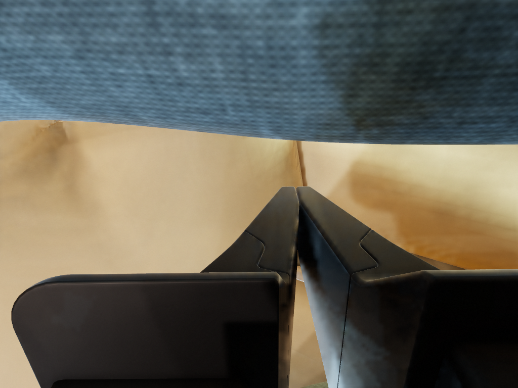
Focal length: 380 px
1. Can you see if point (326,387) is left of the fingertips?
no
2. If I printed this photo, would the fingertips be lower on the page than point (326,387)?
no
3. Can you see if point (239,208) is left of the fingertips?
yes
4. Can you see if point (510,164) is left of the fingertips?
no
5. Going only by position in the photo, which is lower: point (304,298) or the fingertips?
point (304,298)
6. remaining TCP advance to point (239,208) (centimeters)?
16.2 centimeters
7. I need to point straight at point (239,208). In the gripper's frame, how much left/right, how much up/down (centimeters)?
left 2.7 centimeters and down 9.8 centimeters
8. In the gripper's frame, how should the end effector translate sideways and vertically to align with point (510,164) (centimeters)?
right 15.1 centimeters and down 4.3 centimeters
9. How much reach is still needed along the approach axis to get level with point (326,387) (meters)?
0.015 meters
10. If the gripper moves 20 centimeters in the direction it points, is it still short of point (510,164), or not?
no
